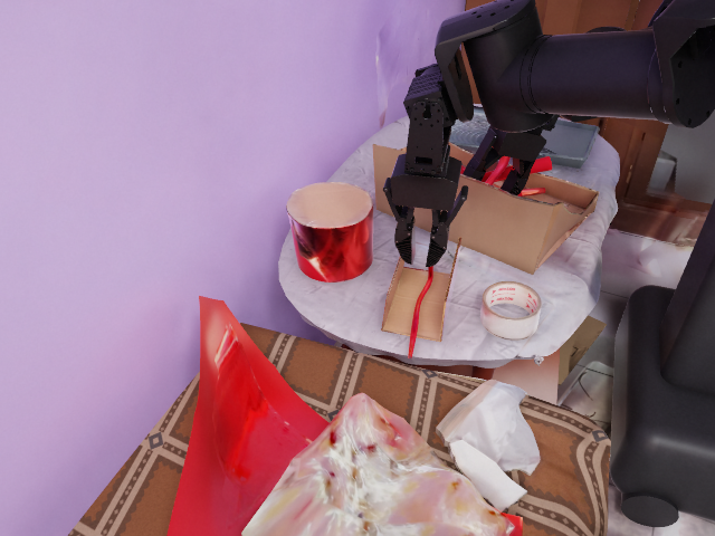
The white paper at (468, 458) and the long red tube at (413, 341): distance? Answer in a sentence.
The segment joining the white paper at (468, 458) and the long red tube at (413, 341) has a length of 8 inches.
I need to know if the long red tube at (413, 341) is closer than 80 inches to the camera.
yes
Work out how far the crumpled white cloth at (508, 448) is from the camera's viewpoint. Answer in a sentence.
From the viewpoint of this photo, the crumpled white cloth at (508, 448) is 32 inches away.
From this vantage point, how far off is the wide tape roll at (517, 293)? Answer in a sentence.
By my estimate, the wide tape roll at (517, 293) is 39 inches from the camera.
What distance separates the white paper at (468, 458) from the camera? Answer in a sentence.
Measured from the camera, the white paper at (468, 458) is 31 inches away.
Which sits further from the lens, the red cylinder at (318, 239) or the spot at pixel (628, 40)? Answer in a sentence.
Looking at the spot at pixel (628, 40) and the red cylinder at (318, 239), the one further back is the red cylinder at (318, 239).
